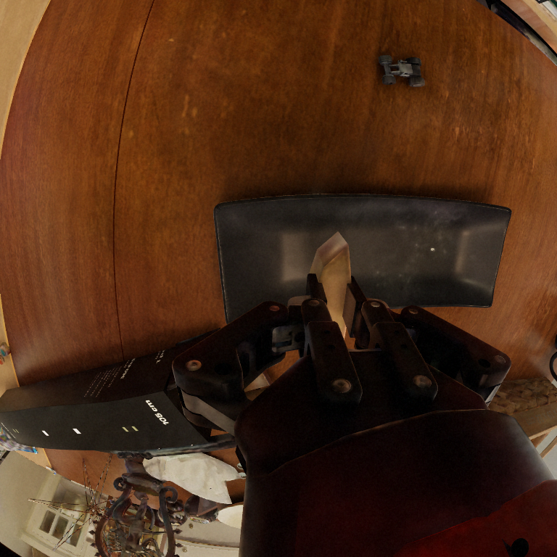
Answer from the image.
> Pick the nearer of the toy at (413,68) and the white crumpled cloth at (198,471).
toy
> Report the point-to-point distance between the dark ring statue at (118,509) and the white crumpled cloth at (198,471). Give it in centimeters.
15
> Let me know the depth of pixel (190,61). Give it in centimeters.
17
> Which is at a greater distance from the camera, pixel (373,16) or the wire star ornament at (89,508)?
wire star ornament at (89,508)
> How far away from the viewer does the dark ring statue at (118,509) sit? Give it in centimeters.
26
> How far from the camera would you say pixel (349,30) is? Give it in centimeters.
16
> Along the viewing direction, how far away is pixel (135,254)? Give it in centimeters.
23
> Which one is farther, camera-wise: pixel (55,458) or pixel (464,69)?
pixel (55,458)
